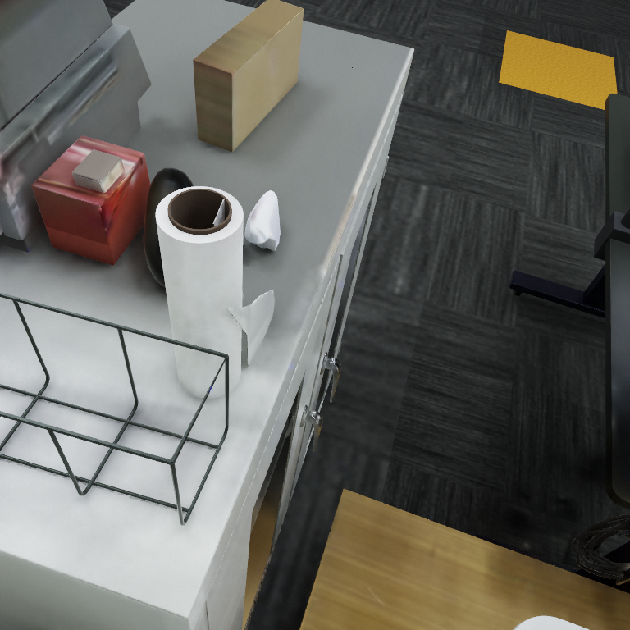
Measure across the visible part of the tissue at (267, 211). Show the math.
Real size: about 6.2 cm
Edges: (259, 246), (273, 191)
Size in pixels = sqrt((273 - 259)^2 + (246 - 191)^2) = 57 px
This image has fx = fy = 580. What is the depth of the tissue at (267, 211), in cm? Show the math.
Depth = focal length * real size / size in pixels = 580 * 6.2 / 57 = 63.1 cm
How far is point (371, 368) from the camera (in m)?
1.76
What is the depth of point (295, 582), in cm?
136.2
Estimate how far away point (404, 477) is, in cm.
155.7
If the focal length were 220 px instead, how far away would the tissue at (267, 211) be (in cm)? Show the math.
Depth = focal length * real size / size in pixels = 220 * 6.2 / 57 = 23.9 cm
